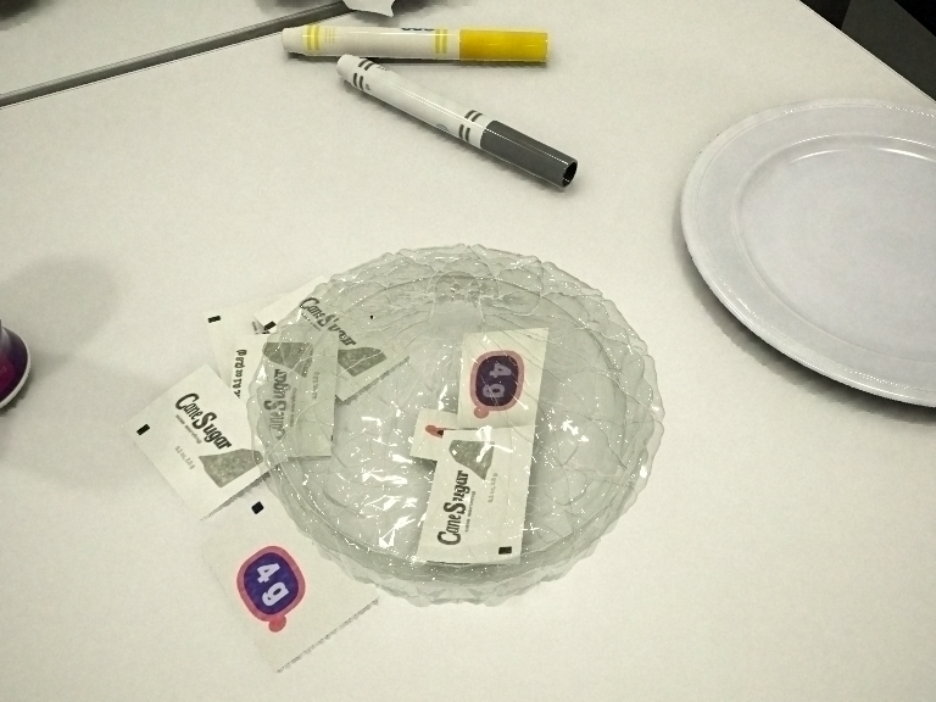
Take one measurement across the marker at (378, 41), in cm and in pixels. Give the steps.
True size ~ 9.2 cm
Edges: (281, 39), (459, 44)
Size in pixels = sqrt((459 - 281)**2 + (44 - 39)**2) = 178 px
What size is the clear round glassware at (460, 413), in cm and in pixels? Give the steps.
True size ~ 12.5 cm
Edges: (251, 433), (660, 395)
Size in pixels = sqrt((660 - 251)**2 + (433 - 395)**2) = 411 px
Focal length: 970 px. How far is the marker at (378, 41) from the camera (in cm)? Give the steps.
Depth = focal length * true size / size in pixels = 970 * 9.2 / 178 = 50.1 cm
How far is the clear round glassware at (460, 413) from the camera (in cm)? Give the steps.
Depth = focal length * true size / size in pixels = 970 * 12.5 / 411 = 29.5 cm
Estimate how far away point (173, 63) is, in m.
0.507
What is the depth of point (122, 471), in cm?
35.1
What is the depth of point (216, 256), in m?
0.419
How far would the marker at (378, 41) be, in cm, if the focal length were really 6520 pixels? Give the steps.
Depth = focal length * true size / size in pixels = 6520 * 9.2 / 178 = 337.0 cm
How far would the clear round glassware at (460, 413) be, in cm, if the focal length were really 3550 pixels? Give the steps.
Depth = focal length * true size / size in pixels = 3550 * 12.5 / 411 = 108.0 cm
